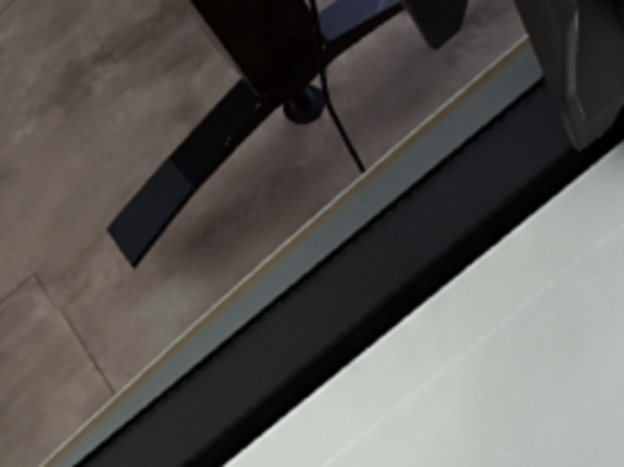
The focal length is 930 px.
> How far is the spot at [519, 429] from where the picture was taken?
26.5 centimetres
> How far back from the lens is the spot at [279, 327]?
34.8 centimetres
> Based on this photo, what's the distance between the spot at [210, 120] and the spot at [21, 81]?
51.9 centimetres
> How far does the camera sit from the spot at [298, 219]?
126.7 centimetres
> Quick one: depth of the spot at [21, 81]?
150.0 centimetres
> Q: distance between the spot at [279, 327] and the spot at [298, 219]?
92.0 centimetres
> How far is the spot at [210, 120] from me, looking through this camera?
114.1 centimetres
